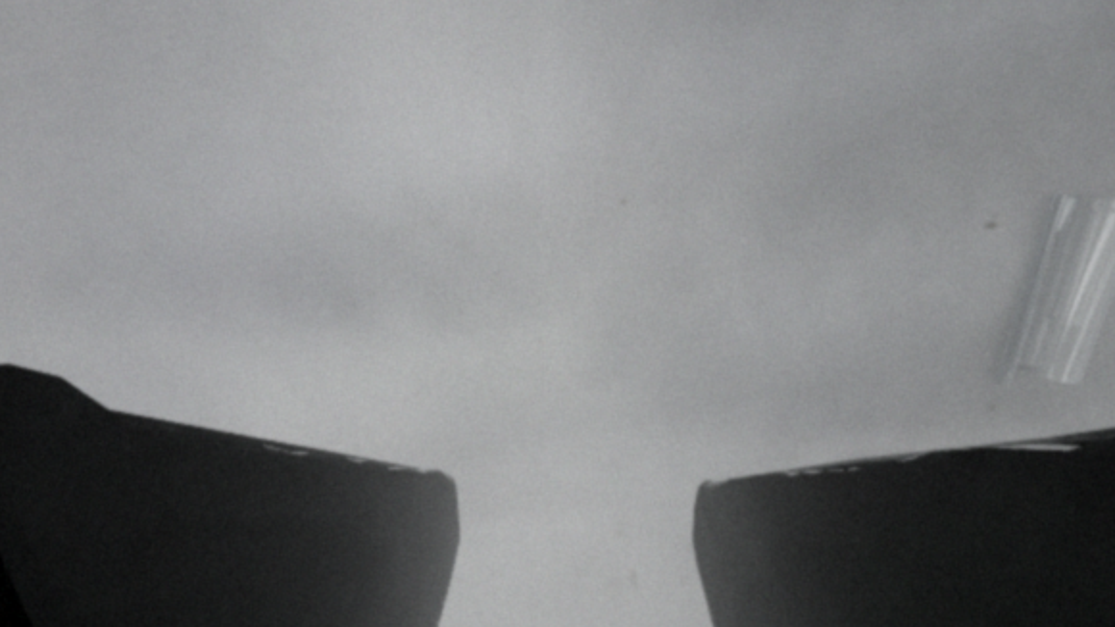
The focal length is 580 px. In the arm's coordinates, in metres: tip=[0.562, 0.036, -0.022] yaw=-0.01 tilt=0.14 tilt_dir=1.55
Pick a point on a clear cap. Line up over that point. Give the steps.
Clear cap: at (1048, 354)
Going straight down, the gripper lands at: (569, 322)
Offset right in the image ≈ 0.105 m
Offset up in the image ≈ -0.005 m
Image right, in the arm's axes = (cos(yaw), sin(yaw)) = (cos(-0.01), sin(-0.01)) = (1.000, -0.010)
Image up, in the arm's axes = (-sin(yaw), cos(yaw)) = (0.010, 1.000)
Move = offset right · image right + offset up · image up = 0.105 · (1.000, -0.010) + (-0.005) · (0.010, 1.000) = (0.105, -0.006) m
New position = tip + move = (0.562, 0.036) + (0.105, -0.006) = (0.667, 0.030) m
Distance to move = √(0.105² + (-0.006)²) = 0.105 m
Lined up already (within 0.02 m)? 0.105 ≥ 0.02, so no
